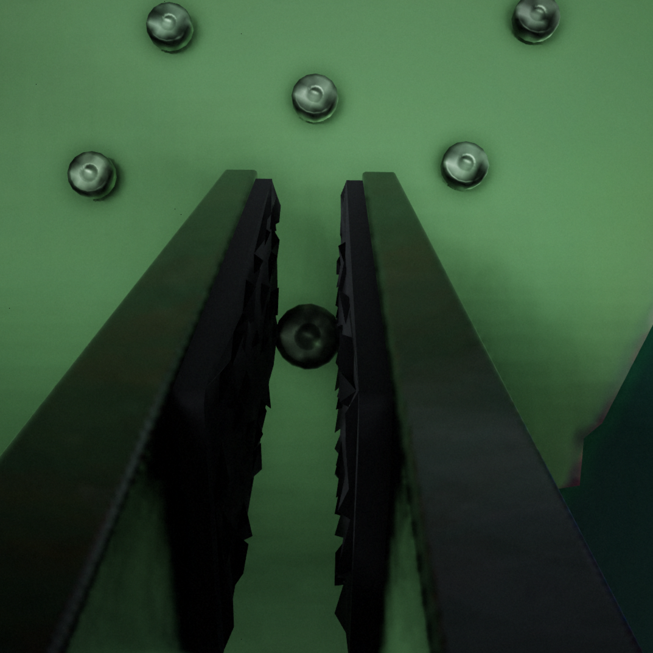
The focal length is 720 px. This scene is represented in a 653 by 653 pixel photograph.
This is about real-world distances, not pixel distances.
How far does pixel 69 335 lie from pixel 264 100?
0.058 m

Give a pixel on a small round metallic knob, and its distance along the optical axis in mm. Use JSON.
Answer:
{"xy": [315, 342], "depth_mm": 94}

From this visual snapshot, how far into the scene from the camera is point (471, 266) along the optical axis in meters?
0.136

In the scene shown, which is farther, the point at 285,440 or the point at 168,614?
the point at 285,440

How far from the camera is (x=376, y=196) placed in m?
0.077

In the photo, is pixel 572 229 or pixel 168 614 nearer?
pixel 168 614

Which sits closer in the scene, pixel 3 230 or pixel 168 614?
pixel 168 614

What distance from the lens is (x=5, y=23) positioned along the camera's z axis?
139mm

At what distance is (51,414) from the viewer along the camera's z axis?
1.51 inches

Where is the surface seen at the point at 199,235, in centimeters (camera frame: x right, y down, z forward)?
(-1.2, -0.8, 6.5)

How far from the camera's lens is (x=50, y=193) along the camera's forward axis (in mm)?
137

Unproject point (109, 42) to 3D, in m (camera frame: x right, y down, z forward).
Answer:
(-0.042, -0.055, 0.139)

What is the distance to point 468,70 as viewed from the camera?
5.44 inches

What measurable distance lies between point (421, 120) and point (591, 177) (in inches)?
1.34

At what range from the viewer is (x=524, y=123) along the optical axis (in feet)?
0.451

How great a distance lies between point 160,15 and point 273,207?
0.233 ft

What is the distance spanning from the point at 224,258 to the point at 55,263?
8.6 cm

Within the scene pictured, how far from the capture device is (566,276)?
135mm
